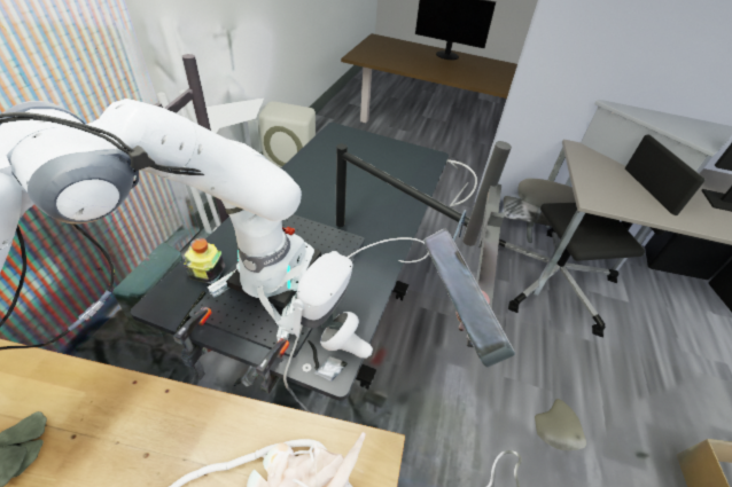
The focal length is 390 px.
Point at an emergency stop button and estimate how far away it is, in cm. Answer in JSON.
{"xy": [203, 264], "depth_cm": 104.6}
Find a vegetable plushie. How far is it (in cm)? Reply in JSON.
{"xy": [10, 458], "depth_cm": 73.4}
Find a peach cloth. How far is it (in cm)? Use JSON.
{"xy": [321, 476], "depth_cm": 71.6}
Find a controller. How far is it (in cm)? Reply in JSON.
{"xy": [343, 336], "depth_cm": 86.6}
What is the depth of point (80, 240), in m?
1.591
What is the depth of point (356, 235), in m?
1.293
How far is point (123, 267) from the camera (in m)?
1.838
